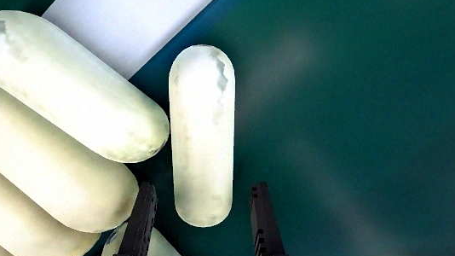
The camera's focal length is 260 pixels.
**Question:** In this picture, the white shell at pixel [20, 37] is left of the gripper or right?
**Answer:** Left.

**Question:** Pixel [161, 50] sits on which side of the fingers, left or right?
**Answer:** Left.

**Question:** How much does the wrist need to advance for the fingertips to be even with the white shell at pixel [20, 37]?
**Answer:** 2.3 centimeters.

